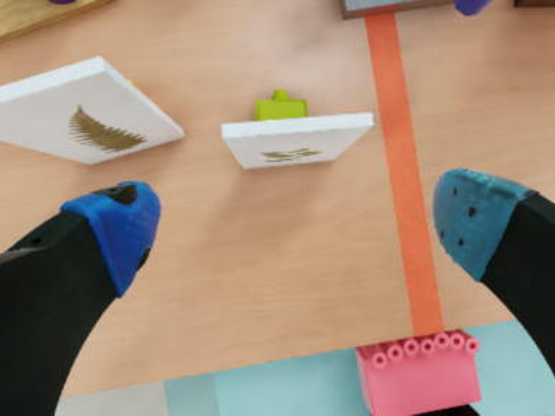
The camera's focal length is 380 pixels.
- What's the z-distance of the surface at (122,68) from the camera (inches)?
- approx. 9.5 inches
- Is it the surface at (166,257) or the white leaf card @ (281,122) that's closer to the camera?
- the white leaf card @ (281,122)
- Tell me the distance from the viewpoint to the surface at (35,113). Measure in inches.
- approx. 5.9 inches
